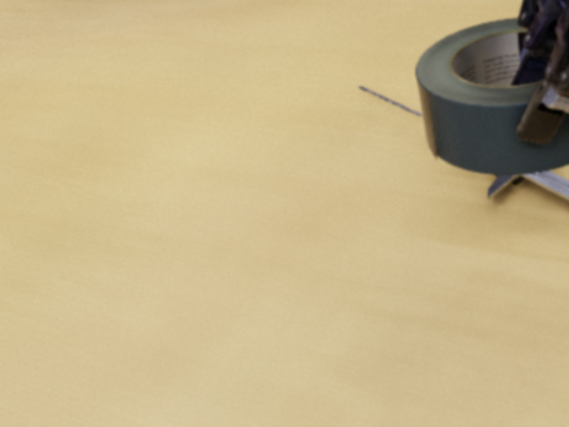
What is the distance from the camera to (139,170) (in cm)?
86.4

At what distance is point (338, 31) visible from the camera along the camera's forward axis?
973mm

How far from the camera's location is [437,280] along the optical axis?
2.034 ft

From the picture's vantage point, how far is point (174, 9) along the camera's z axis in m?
1.153

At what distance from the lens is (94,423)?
2.035 feet

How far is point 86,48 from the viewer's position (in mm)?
1133

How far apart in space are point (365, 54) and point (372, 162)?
20.4 cm

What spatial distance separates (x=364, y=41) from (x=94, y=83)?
33.9cm

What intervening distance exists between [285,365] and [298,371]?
13 millimetres

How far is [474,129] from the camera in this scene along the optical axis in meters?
0.482

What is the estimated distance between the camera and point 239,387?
60.2 centimetres

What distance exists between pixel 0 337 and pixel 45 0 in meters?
0.735

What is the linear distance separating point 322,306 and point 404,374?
0.099 meters

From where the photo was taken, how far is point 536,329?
21.87 inches

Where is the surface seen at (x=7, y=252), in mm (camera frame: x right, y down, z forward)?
(-254, 36, 820)

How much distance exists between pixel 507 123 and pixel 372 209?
0.813 feet

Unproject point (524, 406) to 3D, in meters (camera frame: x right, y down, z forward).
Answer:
(0.153, 0.123, 0.514)

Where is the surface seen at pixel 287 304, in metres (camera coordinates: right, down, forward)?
(0.004, 0.071, 0.651)
